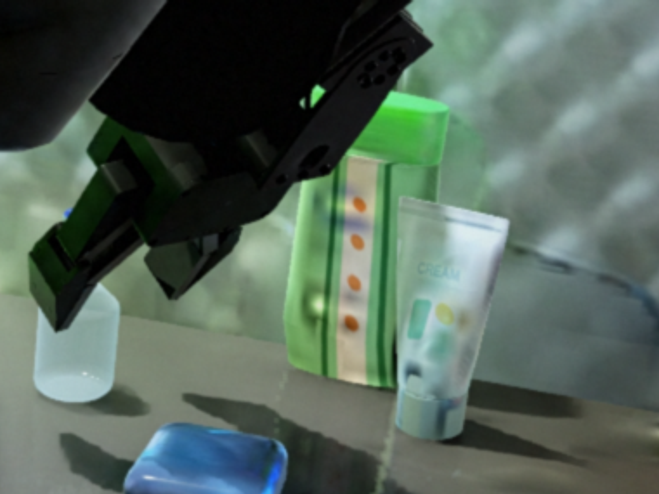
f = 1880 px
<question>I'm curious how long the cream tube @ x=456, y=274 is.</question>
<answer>9.5 cm</answer>
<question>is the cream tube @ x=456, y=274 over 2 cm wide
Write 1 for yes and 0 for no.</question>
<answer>1</answer>
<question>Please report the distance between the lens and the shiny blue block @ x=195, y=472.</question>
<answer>83.4 cm</answer>
